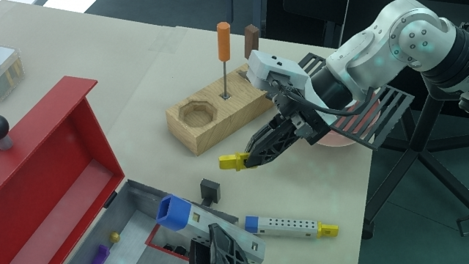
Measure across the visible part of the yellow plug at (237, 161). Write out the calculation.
Physical size ≈ 2.3 cm
Opposite edges: (235, 151), (239, 171)
Size in pixels = sqrt((239 - 235)^2 + (171 - 151)^2) = 20 px
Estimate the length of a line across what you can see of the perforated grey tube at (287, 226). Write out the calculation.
Physical size ≈ 9.0 cm
Opposite edges: (244, 224), (318, 229)
Size in pixels = sqrt((318 - 244)^2 + (229 - 224)^2) = 74 px
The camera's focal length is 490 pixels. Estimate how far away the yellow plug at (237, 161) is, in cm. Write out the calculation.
Depth = focal length * physical size / size in pixels = 490 * 2.3 / 20 = 56.4 cm
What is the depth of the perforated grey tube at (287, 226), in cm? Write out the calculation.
Depth = focal length * physical size / size in pixels = 490 * 9.0 / 74 = 59.6 cm
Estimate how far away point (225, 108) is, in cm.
71.4
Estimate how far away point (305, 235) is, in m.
0.610
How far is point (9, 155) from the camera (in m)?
0.390
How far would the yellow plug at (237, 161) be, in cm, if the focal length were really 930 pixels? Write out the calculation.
Depth = focal length * physical size / size in pixels = 930 * 2.3 / 20 = 107.0 cm
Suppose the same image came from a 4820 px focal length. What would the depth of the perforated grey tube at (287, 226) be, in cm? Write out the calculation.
Depth = focal length * physical size / size in pixels = 4820 * 9.0 / 74 = 586.2 cm
